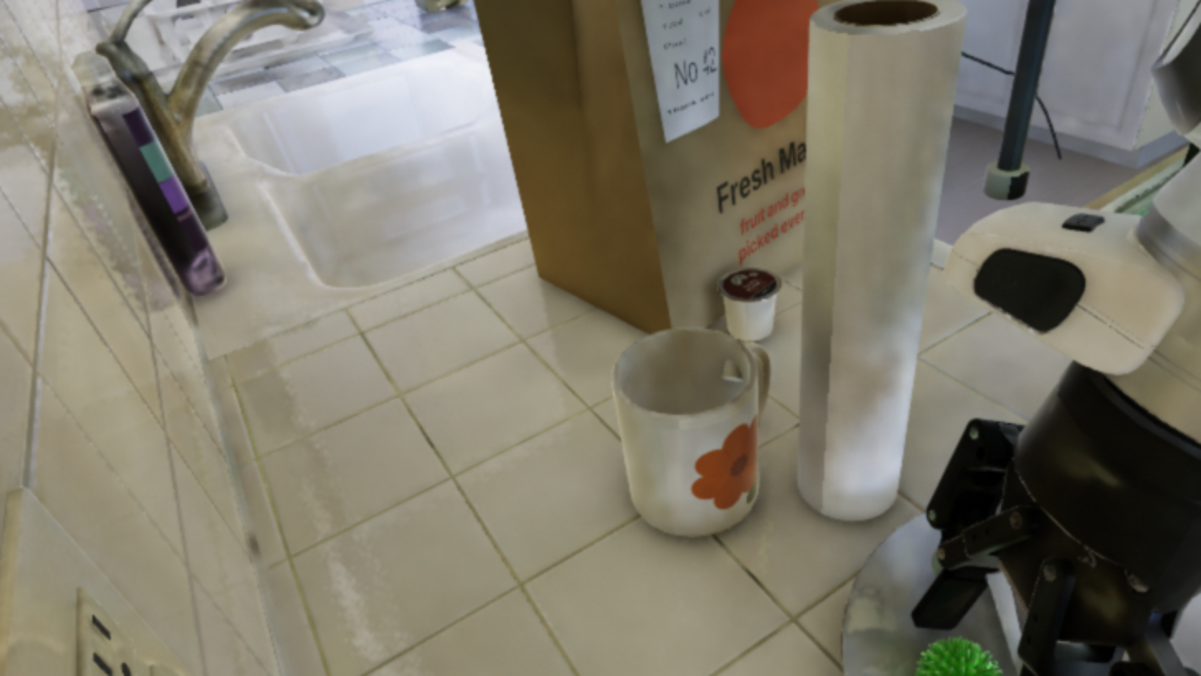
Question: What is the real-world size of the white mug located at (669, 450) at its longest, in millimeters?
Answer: About 125 mm

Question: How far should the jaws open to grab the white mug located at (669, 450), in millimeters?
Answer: About 82 mm

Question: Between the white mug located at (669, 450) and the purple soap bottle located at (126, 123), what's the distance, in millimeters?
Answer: About 594 mm

